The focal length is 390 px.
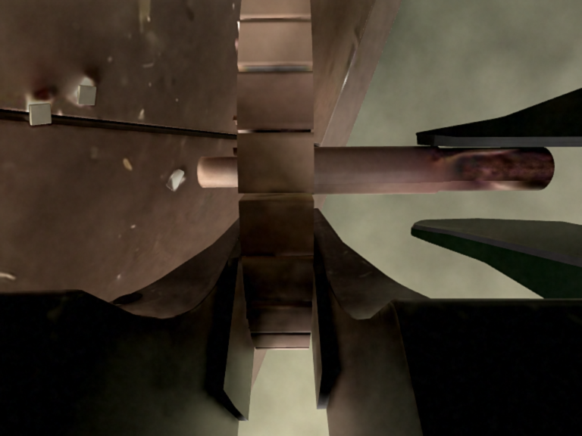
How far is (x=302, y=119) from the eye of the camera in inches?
3.29

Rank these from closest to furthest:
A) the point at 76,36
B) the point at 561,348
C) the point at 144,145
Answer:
the point at 561,348, the point at 76,36, the point at 144,145

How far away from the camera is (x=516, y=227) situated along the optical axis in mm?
148

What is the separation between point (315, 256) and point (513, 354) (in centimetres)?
6.7

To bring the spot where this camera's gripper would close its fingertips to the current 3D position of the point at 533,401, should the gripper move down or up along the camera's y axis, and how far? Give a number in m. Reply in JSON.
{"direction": "down", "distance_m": 0.016}

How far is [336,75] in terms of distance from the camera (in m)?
0.429

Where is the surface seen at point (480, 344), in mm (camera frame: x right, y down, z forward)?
(13, 9, 27)

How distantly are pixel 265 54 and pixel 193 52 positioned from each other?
17.1 centimetres

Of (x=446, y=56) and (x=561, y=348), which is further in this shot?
(x=446, y=56)

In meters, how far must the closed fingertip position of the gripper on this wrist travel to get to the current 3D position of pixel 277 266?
0.050

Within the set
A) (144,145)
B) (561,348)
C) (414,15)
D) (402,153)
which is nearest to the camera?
(561,348)

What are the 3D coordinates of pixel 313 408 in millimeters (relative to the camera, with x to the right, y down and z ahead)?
(37, 313, 646)

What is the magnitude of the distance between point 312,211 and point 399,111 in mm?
484

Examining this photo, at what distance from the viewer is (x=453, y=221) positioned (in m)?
0.154

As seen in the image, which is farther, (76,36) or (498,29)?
(498,29)

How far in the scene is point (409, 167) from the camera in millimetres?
138

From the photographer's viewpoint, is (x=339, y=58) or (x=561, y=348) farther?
(x=339, y=58)

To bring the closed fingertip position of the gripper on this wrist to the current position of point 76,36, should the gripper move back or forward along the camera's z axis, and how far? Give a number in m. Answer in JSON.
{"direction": "forward", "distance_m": 0.035}

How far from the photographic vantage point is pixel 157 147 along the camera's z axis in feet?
0.800

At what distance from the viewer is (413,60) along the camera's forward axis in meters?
0.510

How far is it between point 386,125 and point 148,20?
15.47 inches

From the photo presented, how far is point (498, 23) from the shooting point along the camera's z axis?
465 mm

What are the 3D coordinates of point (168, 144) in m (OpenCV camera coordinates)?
(-0.078, -0.047, 0.251)

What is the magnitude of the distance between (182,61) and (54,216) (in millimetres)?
112

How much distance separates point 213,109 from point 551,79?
15.79 inches

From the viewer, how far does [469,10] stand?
0.476m

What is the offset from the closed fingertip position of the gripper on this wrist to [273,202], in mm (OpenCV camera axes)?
(0, 1, -53)
